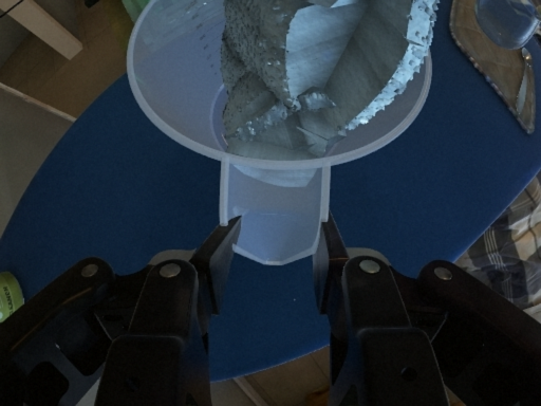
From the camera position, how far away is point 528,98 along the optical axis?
0.209 meters

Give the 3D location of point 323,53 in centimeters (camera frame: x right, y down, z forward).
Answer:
(1.8, -4.9, 7.0)

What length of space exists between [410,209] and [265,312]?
0.158 m

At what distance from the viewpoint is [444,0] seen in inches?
8.64

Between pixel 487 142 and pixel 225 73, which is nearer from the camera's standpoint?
pixel 225 73

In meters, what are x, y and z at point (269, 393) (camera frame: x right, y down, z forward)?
(-0.003, 1.040, 1.072)

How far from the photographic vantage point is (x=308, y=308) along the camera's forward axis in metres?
0.198

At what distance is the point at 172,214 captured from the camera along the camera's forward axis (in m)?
0.201

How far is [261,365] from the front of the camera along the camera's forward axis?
19.8 cm

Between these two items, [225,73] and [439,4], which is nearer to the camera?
[225,73]

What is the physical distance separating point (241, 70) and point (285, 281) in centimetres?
16.1

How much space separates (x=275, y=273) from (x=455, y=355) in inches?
6.38

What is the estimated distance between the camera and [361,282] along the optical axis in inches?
1.87

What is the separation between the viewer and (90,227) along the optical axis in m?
0.201

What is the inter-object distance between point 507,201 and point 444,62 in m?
0.188

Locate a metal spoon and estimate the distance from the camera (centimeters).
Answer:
(523, 90), 20.0 centimeters

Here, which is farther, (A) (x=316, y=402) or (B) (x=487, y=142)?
(A) (x=316, y=402)

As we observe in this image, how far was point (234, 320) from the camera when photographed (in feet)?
0.651
